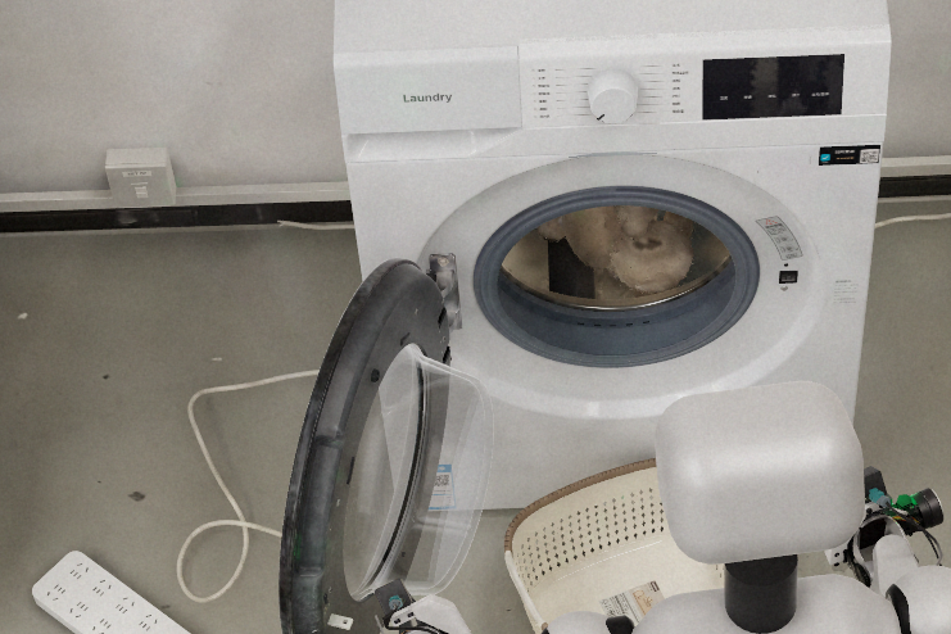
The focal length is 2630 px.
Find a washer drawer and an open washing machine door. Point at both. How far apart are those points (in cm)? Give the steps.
Washer drawer: at (458, 93), depth ~ 282.9 cm
Open washing machine door: at (362, 478), depth ~ 284.7 cm
Gap in the image plane ~ 42.6 cm
Depth gap = 284.7 - 282.9 = 1.8 cm
Straight-line distance = sqrt(gap in the image plane**2 + depth gap**2) = sqrt(42.6**2 + 1.8**2) = 42.6 cm
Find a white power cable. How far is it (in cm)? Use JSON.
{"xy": [211, 462], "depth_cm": 355.4}
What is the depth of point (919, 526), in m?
2.75
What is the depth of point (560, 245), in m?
3.43
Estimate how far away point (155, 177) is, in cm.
367.1
